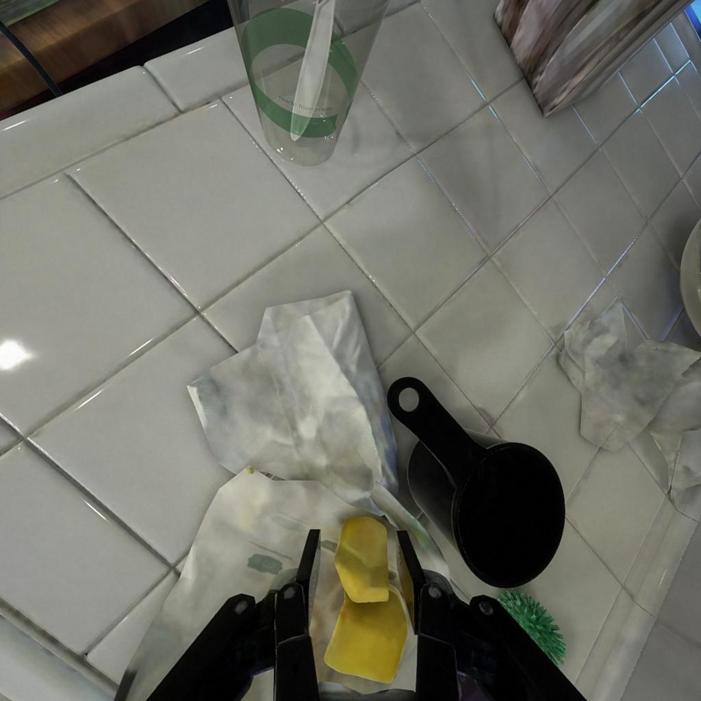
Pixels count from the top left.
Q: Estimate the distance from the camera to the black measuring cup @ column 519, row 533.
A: 0.148 metres.
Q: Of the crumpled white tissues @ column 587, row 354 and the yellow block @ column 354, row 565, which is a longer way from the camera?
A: The crumpled white tissues.
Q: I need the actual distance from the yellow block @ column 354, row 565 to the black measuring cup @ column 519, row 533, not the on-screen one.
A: 0.109 metres.
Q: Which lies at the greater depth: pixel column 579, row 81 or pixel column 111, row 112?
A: Pixel column 579, row 81.
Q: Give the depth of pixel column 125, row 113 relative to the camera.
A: 0.148 metres.
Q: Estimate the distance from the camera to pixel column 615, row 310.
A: 0.214 metres.
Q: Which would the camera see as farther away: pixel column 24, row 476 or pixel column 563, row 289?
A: Pixel column 563, row 289.
